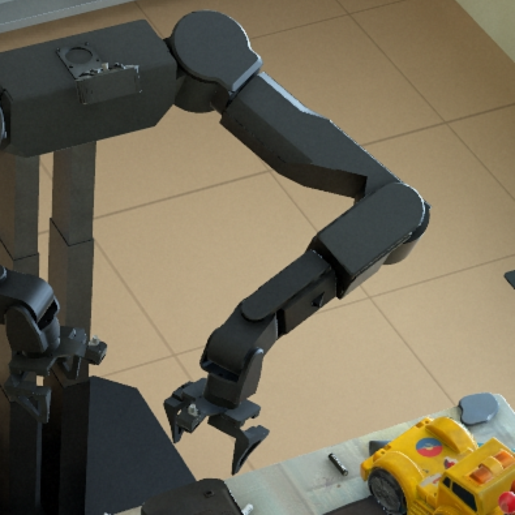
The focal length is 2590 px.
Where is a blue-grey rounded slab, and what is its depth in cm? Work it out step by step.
Pixel: (471, 410)
Endpoints: (461, 412), (499, 406)
Span in pixels = √((499 − 461)² + (412 − 406)²) = 38 px
Physical span ≈ 6.0 cm
Depth = focal length × physical span / span in pixels = 2590 × 6.0 / 38 = 408.9 cm
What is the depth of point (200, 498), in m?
3.769
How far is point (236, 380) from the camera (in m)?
3.670
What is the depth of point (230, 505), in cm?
376.0
